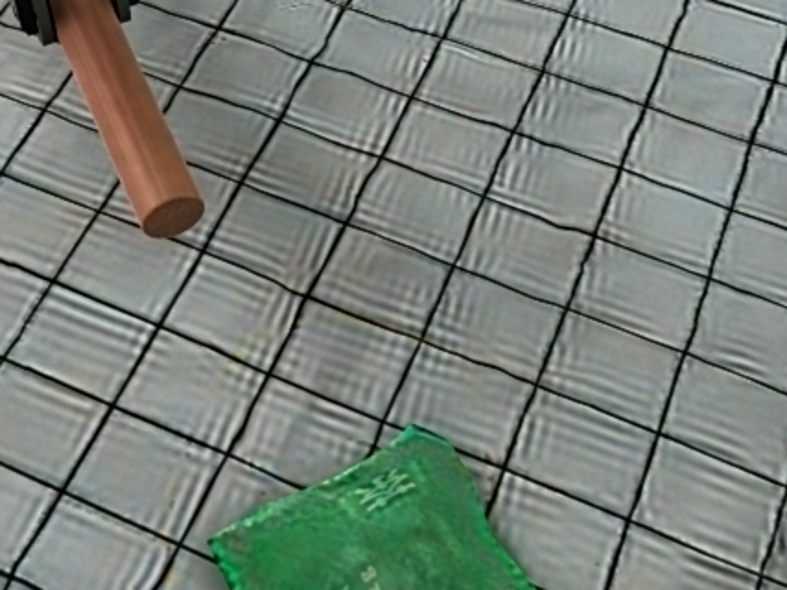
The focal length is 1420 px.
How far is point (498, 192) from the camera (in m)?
0.60
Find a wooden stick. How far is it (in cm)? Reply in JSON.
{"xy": [148, 185], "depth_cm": 53.5}
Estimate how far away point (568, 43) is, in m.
0.65
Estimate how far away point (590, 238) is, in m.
0.58
